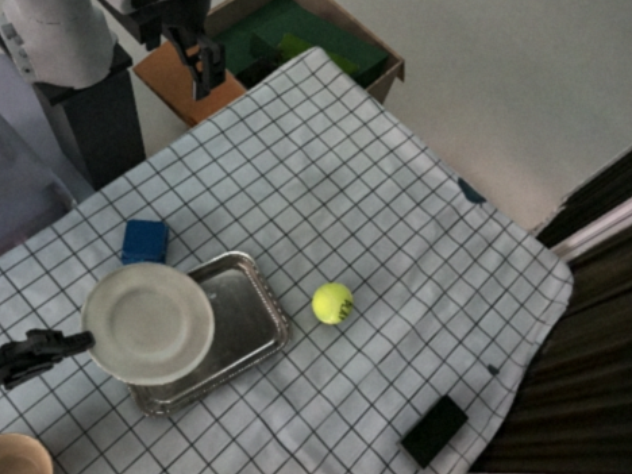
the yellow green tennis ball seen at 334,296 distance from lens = 84 centimetres.
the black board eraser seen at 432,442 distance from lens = 81 centimetres.
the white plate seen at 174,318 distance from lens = 77 centimetres.
